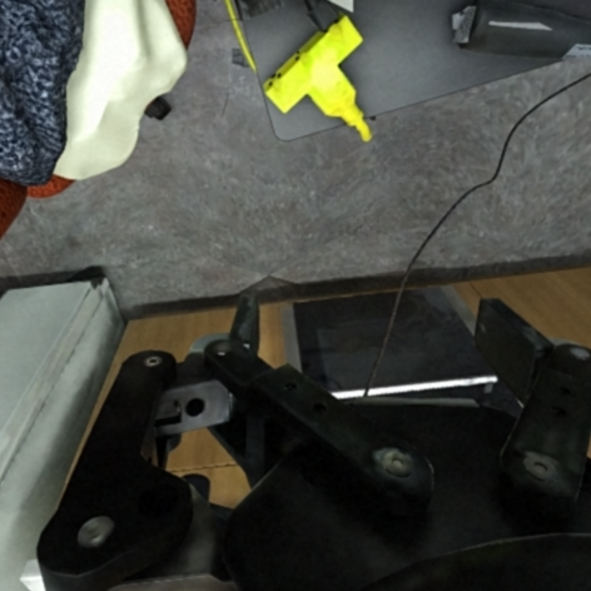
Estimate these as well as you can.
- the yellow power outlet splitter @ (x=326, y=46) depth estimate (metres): 0.37
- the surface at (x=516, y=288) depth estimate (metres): 1.41
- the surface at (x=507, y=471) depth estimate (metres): 0.08
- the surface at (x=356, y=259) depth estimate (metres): 1.50
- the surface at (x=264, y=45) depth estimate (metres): 0.40
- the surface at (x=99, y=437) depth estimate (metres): 0.08
